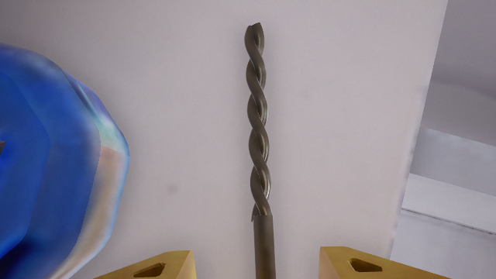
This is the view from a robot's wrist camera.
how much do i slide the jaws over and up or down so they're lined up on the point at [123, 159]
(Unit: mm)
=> 32 millimetres left / 16 millimetres up.
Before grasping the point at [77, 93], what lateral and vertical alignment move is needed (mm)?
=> 38 millimetres left / 35 millimetres up.
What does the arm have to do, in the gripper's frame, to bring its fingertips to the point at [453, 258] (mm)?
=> 144 millimetres right / 145 millimetres down / 149 millimetres forward.
